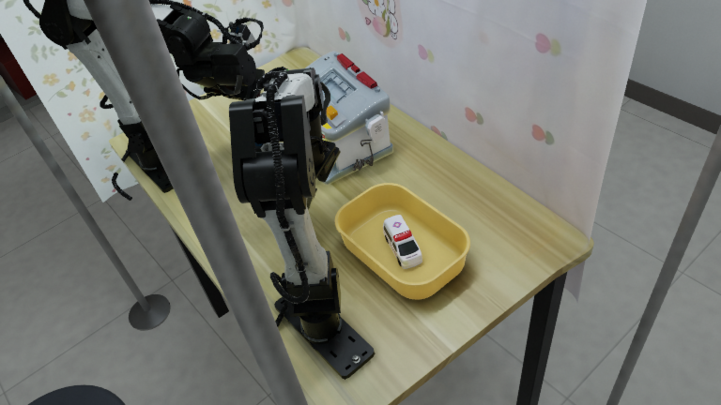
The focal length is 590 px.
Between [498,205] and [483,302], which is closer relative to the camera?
[483,302]

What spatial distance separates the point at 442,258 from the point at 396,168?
267 mm

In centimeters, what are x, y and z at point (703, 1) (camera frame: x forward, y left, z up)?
(206.6, -119.4, 70.1)

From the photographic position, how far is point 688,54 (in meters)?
2.213

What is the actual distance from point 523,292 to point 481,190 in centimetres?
25.5

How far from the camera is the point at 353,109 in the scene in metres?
1.203

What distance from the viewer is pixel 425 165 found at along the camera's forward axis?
127.3 cm

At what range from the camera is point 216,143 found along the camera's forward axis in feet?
4.615

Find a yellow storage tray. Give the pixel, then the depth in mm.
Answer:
(418, 283), 985 mm

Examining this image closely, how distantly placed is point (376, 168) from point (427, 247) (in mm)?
251

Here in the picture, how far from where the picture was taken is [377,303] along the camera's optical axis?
104.2 centimetres

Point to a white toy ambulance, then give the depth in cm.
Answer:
(413,255), 107.1 cm

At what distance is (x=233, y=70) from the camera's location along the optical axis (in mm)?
1056

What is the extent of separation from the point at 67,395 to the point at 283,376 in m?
1.069

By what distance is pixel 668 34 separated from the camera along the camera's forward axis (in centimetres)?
222.8

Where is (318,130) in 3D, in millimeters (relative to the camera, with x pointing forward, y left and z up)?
(995, 70, 120)

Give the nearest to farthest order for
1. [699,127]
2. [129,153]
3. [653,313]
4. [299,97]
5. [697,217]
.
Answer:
[299,97], [697,217], [653,313], [129,153], [699,127]

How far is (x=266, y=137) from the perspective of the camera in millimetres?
756

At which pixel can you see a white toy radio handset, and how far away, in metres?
(372, 124), 1.180 metres

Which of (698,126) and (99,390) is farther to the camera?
(698,126)
